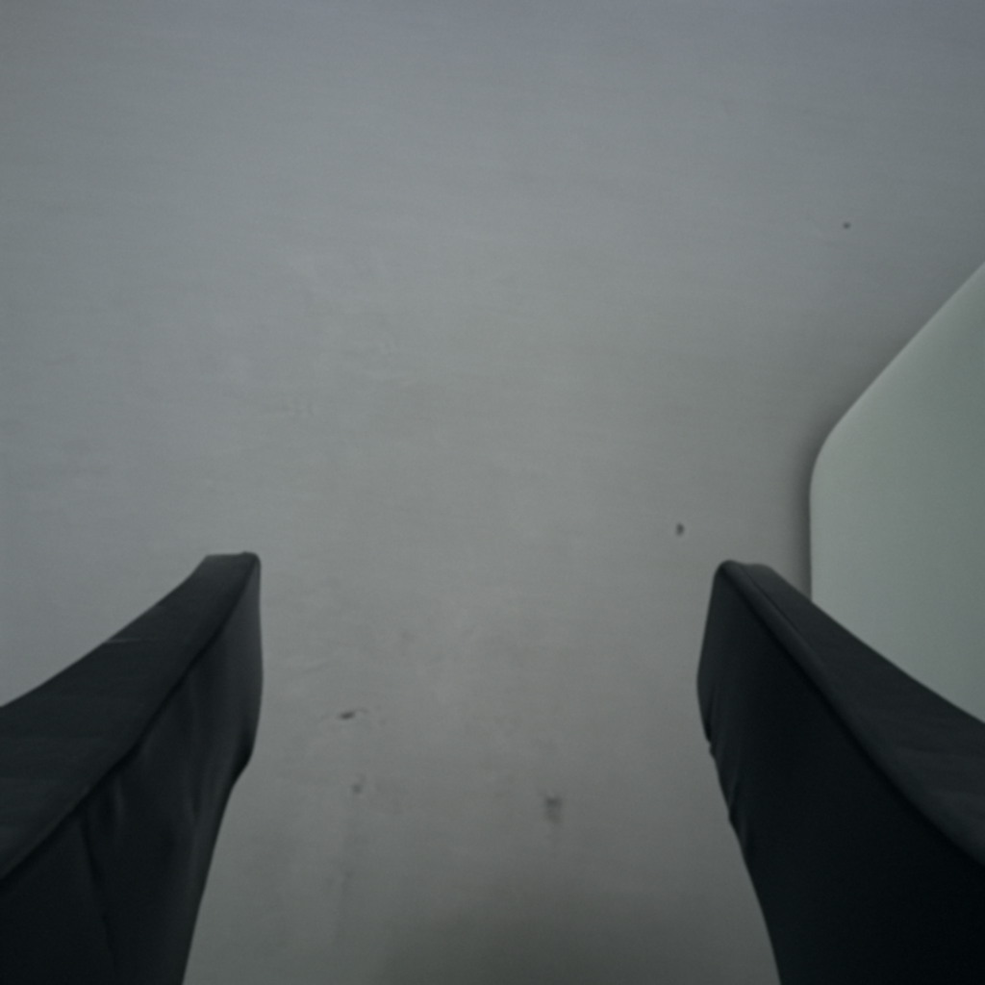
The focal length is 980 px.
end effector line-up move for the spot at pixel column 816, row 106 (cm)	13 to the right; 3 up
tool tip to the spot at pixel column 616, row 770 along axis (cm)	15
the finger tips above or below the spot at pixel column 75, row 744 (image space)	above
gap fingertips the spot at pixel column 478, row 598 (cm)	22
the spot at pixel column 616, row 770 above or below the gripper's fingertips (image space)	below
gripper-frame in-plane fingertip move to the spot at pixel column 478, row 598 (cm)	1 to the left; 12 down
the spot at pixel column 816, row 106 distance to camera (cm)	38
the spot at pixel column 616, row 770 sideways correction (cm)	4 to the right
